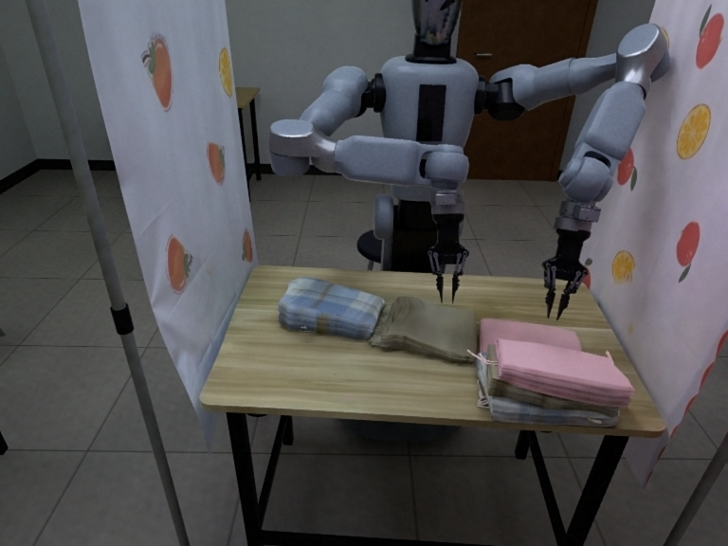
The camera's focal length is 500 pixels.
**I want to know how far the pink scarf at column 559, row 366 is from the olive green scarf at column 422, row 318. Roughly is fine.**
38 centimeters

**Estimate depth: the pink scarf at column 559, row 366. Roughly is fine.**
102 centimeters

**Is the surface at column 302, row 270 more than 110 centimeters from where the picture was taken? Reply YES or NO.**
YES

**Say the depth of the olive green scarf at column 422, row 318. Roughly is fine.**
131 centimeters

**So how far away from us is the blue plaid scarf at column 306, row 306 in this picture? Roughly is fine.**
129 centimeters

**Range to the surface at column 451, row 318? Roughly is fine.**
133 centimeters

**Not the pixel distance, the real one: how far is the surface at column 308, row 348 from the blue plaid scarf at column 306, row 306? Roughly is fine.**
11 centimeters

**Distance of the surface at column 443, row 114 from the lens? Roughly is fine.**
133 centimeters

